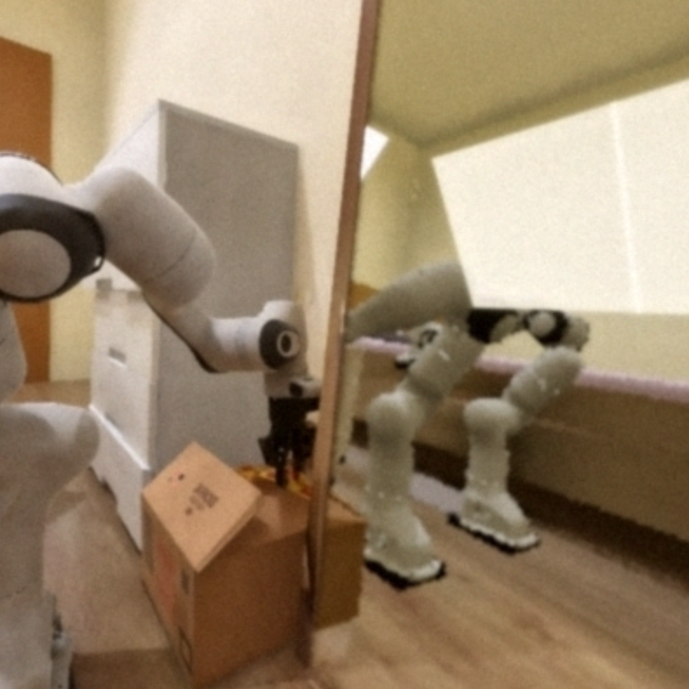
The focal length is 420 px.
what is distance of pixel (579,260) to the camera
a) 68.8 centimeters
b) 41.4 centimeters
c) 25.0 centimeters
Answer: b)
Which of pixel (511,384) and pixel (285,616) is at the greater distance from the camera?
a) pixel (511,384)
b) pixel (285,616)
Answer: b)
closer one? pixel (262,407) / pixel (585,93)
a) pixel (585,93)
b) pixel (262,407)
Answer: a)
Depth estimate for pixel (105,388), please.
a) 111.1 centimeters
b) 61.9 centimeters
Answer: a)
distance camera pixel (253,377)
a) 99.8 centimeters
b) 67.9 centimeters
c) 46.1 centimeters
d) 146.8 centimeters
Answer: a)
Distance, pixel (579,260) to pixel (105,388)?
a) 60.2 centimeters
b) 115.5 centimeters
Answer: b)
